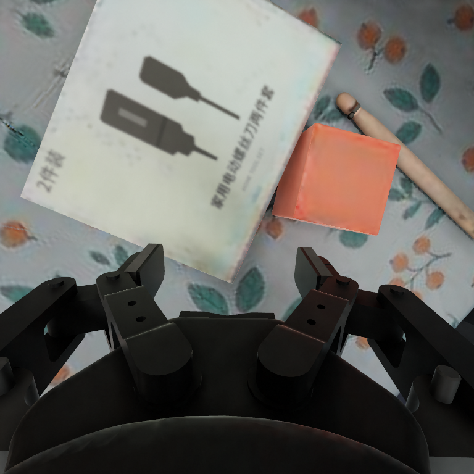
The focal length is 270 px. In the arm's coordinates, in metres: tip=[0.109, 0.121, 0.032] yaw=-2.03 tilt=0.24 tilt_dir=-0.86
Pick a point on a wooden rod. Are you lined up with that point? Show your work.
Wooden rod: pixel (458, 214)
Going straight down, the gripper lands at: (224, 245)
Gap right in the picture ≈ 0.235 m
Gap up in the picture ≈ 0.027 m
Picture right, in the arm's axes = (cos(yaw), sin(yaw)) = (cos(-2.03), sin(-2.03)) = (-0.443, -0.896)
Picture up, in the arm's axes = (-sin(yaw), cos(yaw)) = (0.896, -0.443)
Move = gap right × picture right + gap up × picture up = 0.235 × (-0.443, -0.896) + 0.027 × (0.896, -0.443) = (-0.080, -0.223) m
Target = tip + move = (0.109, 0.121) + (-0.080, -0.223) = (0.029, -0.102) m
Length of the move = √((-0.080)² + (-0.223)²) = 0.237 m
Lined up (within 0.02 m)? 0.237 ≥ 0.02, so no
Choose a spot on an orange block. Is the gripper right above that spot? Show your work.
Orange block: pixel (326, 158)
Going straight down, the gripper lands at: (224, 245)
Gap right in the picture ≈ 0.071 m
Gap up in the picture ≈ 0.065 m
Picture right, in the arm's axes = (cos(yaw), sin(yaw)) = (cos(-2.03), sin(-2.03)) = (-0.443, -0.896)
Picture up, in the arm's axes = (-sin(yaw), cos(yaw)) = (0.896, -0.443)
Move = gap right × picture right + gap up × picture up = 0.071 × (-0.443, -0.896) + 0.065 × (0.896, -0.443) = (0.027, -0.092) m
Target = tip + move = (0.109, 0.121) + (0.027, -0.092) = (0.136, 0.029) m
Length of the move = √(0.027² + (-0.092)²) = 0.096 m
Lined up (within 0.02 m)? 0.096 ≥ 0.02, so no
